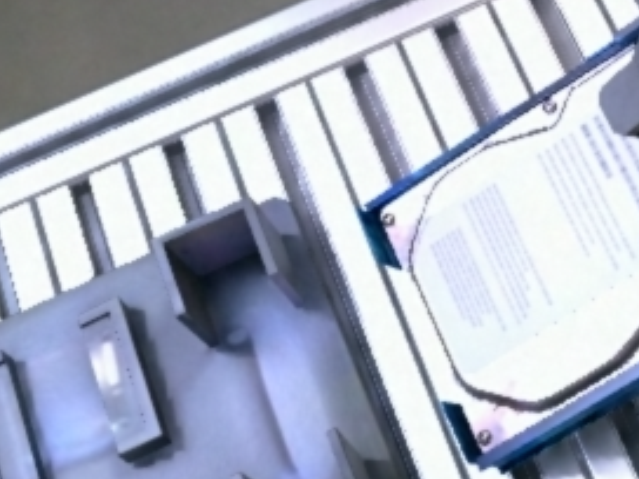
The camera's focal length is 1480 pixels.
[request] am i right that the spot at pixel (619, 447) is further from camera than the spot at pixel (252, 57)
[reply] No.
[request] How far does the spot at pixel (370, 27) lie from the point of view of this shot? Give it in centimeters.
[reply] 60.5 cm.
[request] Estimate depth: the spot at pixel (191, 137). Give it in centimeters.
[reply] 60.7 cm.
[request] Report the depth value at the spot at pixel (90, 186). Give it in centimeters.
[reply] 62.0 cm.
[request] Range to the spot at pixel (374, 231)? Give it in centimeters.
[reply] 54.9 cm.
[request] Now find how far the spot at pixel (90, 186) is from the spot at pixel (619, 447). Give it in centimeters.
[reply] 24.2 cm.
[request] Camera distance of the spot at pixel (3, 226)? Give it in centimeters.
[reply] 61.4 cm.
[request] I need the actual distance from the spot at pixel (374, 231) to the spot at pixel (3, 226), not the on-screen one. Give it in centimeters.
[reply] 16.0 cm.
